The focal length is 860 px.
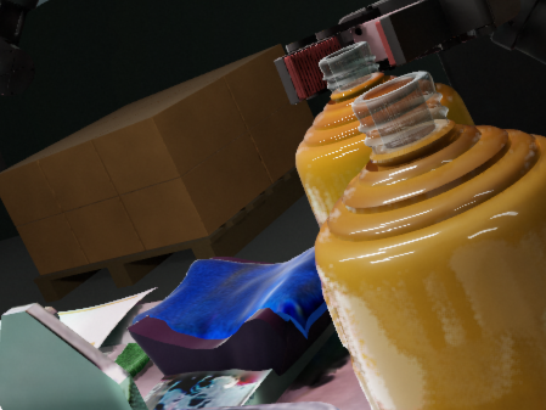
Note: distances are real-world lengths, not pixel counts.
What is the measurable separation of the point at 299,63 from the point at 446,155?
182 mm

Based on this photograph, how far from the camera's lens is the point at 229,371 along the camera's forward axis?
0.576m

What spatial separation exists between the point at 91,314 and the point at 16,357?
0.339 metres

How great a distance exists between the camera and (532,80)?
1.031m

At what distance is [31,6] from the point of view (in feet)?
3.744

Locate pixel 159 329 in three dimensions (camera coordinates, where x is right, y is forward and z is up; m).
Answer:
(-0.080, 0.619, -0.087)

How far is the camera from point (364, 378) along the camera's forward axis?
0.859ft

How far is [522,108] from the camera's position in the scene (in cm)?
105.3

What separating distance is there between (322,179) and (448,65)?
0.741m

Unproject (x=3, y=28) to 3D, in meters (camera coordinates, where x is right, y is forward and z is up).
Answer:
(-0.365, 1.148, 0.239)

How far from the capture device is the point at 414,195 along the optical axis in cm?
23.5

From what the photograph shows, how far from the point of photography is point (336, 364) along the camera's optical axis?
1.838 feet

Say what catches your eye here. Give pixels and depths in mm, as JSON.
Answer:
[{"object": "orange-brown bottle", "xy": [538, 392], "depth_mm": 229}]

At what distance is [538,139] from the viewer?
10.18 inches
